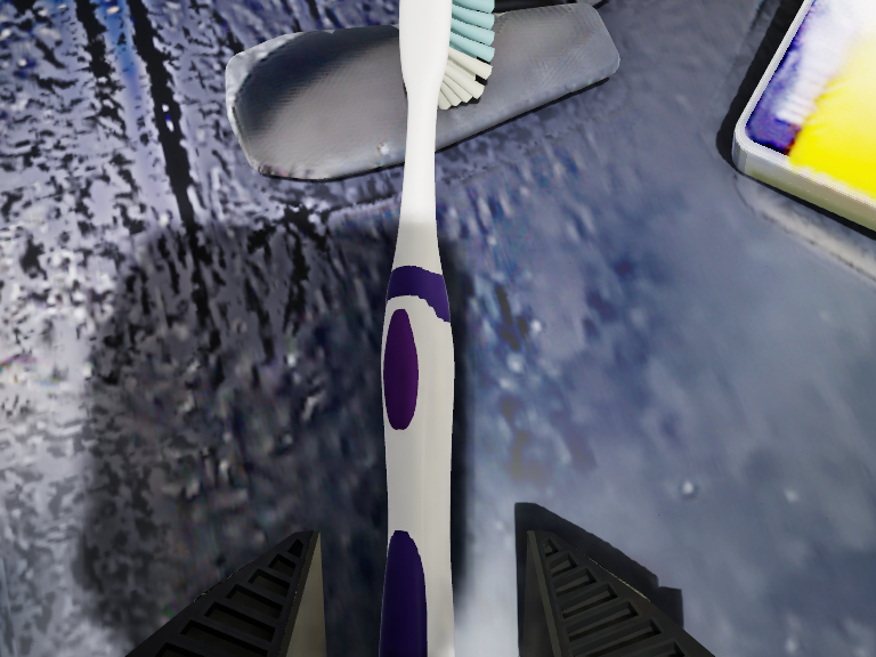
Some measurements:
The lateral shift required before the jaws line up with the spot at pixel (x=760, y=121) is 71 millimetres to the right.
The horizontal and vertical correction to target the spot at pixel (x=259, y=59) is 38 millimetres to the left and 92 millimetres up.
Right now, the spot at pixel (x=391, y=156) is 91 millimetres from the gripper tips.
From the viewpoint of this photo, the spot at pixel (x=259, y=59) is 181 millimetres away.
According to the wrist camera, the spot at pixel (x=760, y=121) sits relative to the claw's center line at 79 millimetres up.
